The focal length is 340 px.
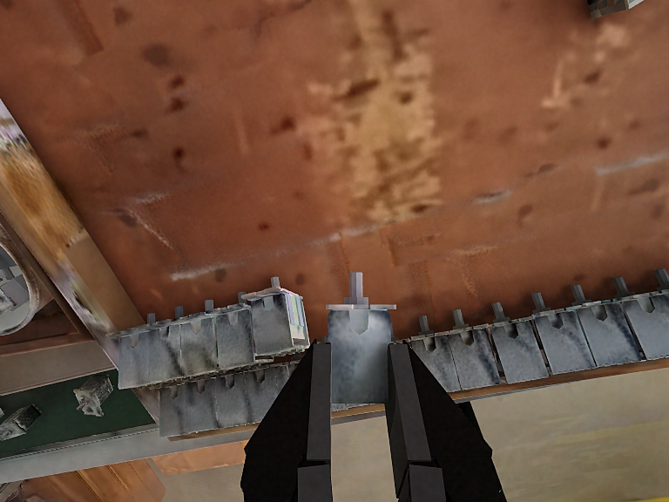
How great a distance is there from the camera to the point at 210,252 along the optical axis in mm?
215

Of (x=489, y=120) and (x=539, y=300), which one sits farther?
(x=539, y=300)

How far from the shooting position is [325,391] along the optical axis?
3.97 inches

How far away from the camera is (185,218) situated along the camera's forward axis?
0.205m

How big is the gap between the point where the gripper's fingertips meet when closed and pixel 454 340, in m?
0.104

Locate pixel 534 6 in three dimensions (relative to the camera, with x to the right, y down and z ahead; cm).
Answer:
(9.0, -10.9, 15.1)

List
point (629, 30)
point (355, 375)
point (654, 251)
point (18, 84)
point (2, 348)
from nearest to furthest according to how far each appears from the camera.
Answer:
point (355, 375)
point (629, 30)
point (18, 84)
point (654, 251)
point (2, 348)

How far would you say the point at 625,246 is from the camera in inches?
7.87

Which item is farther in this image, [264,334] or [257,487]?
[264,334]

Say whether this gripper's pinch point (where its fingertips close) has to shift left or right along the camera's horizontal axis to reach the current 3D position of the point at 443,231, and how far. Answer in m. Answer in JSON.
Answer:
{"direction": "right", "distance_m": 0.056}

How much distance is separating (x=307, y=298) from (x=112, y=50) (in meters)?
0.171

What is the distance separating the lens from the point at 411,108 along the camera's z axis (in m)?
0.172

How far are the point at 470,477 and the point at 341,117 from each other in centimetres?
15.9

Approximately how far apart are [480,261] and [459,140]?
75 millimetres

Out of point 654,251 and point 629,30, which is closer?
point 629,30

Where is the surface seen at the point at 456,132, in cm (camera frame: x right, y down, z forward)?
(6.4, -6.2, 17.6)

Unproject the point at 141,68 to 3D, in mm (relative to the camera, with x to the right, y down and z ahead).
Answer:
(-97, -92, 170)

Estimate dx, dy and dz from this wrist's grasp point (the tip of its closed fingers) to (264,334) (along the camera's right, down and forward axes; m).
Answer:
(-0.049, 0.005, 0.071)

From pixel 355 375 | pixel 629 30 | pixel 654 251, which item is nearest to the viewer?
pixel 355 375

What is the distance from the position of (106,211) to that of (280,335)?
13.1 centimetres

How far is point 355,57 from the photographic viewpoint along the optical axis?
163 mm

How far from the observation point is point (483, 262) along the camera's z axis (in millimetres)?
209

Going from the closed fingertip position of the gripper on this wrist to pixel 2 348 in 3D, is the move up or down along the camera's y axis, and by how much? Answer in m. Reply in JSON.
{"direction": "down", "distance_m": 0.048}

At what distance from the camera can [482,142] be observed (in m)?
0.178

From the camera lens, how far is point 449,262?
210 mm

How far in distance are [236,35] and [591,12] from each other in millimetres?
162

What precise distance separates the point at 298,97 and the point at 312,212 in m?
0.062
